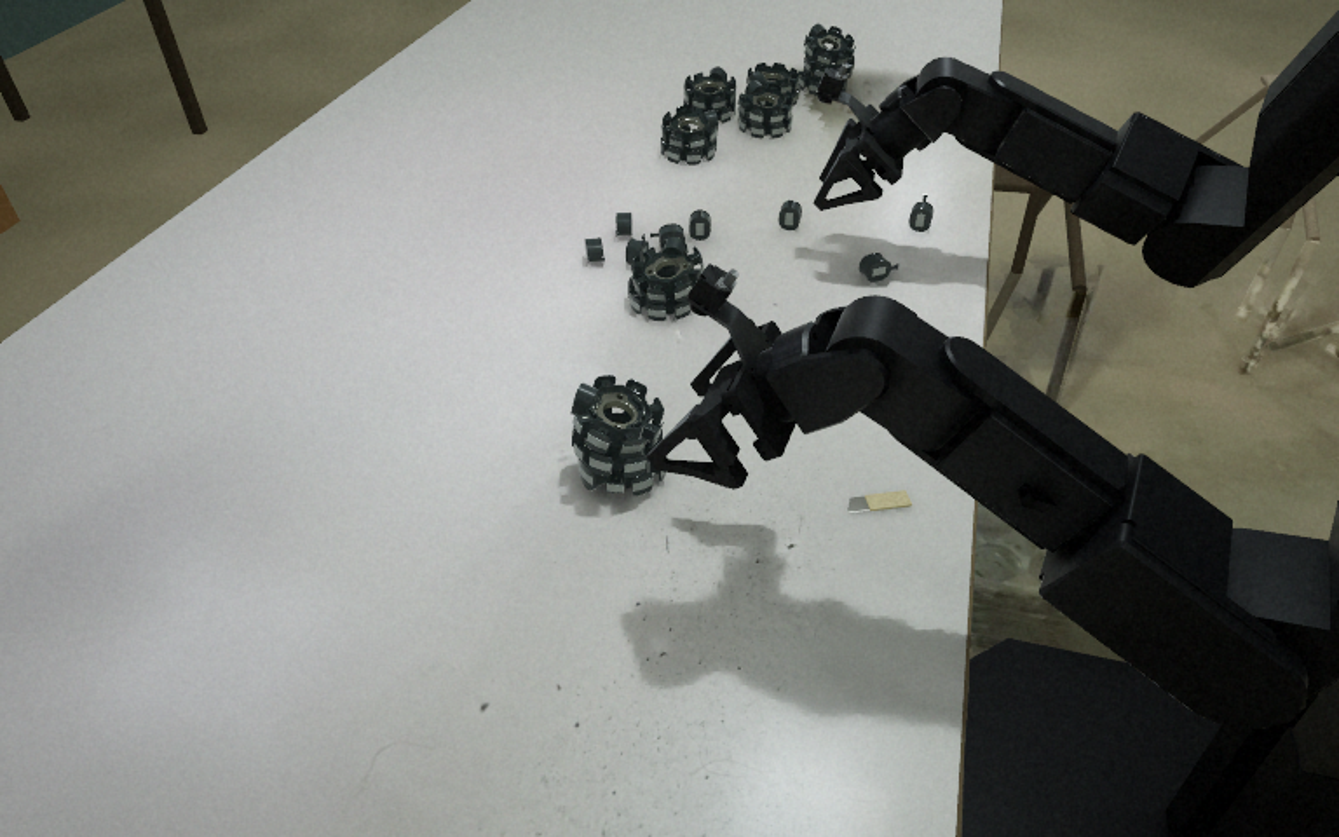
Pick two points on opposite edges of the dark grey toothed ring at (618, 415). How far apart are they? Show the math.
Physical size ≈ 8.8 cm
Endpoints: (572, 406), (662, 425)
Apparent size = √((662 - 572)² + (425 - 406)²) = 92 px
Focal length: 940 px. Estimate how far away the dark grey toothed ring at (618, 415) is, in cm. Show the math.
Depth = focal length · physical size / apparent size = 940 · 8.8 / 92 = 89.9 cm
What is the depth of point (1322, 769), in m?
0.90
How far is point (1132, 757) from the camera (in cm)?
129.3
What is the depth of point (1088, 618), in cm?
63.3
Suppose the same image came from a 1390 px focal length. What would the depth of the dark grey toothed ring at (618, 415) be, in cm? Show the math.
Depth = focal length · physical size / apparent size = 1390 · 8.8 / 92 = 133.0 cm
